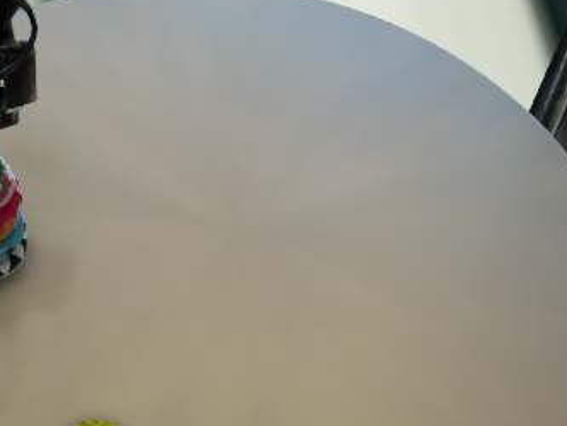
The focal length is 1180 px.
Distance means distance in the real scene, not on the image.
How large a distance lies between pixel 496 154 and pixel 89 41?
54.4 cm

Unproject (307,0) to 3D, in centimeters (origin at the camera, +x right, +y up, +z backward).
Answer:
(3.3, 29.7, -166.8)

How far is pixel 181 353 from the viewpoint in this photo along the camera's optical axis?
123.3 cm

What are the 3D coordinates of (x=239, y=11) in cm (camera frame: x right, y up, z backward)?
(-6.1, 27.8, -163.0)

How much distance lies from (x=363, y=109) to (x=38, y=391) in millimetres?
592

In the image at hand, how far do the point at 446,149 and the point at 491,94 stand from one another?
13.3 centimetres

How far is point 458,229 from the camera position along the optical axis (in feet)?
4.659

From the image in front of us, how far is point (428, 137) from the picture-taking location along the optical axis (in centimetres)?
151.9

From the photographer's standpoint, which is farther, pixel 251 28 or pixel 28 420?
pixel 251 28

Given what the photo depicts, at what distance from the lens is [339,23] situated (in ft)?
5.401

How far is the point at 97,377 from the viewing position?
47.07 inches

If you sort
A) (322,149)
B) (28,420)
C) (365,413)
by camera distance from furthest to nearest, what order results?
(322,149) → (365,413) → (28,420)

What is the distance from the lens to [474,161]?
150.3 cm

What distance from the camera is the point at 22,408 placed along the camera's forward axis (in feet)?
3.793

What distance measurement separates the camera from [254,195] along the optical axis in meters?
1.403

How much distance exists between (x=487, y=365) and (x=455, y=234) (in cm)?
18.6

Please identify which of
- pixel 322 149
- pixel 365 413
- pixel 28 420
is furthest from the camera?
pixel 322 149

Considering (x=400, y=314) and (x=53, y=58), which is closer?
(x=400, y=314)

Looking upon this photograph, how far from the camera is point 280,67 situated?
156.4 cm

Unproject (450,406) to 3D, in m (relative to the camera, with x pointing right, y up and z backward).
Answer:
(0.173, -0.202, -1.247)

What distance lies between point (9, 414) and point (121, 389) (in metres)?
0.117

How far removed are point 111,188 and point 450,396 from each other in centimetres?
45.2

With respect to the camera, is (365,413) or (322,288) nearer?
(365,413)
